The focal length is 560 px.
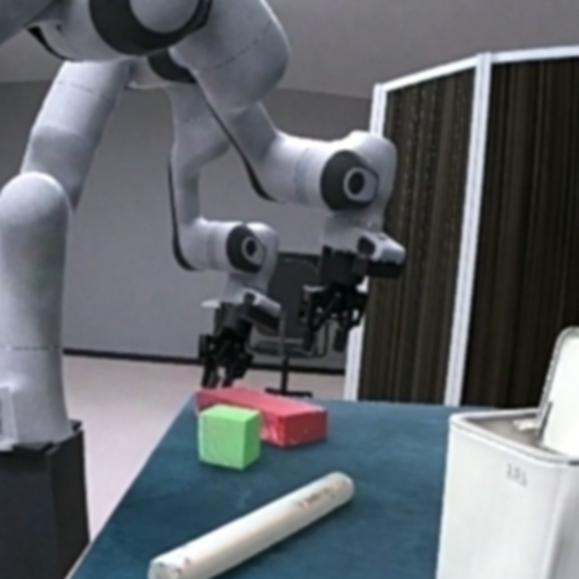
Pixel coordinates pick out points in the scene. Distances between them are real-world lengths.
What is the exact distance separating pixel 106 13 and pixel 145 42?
0.138 feet

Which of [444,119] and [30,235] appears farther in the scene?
[444,119]

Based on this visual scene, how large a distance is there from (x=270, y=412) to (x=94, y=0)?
0.666m

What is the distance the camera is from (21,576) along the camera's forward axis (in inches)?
29.40

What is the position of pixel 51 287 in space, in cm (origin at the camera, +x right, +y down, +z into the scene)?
(-35.0, -0.9, 77.6)

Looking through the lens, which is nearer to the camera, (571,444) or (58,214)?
(571,444)

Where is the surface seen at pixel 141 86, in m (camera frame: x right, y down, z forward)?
(-0.257, -0.344, 0.894)

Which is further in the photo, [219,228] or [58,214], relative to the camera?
[219,228]

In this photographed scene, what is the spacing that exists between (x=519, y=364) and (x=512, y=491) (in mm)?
1269

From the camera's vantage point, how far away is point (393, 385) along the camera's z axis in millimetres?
1918

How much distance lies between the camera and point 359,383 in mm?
2090

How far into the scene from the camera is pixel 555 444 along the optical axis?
17.83 inches

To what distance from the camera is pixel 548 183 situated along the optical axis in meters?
1.481

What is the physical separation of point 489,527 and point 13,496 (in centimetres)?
69.5

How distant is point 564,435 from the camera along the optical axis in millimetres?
447

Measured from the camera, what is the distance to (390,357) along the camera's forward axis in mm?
1945

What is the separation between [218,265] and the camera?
1.062 metres
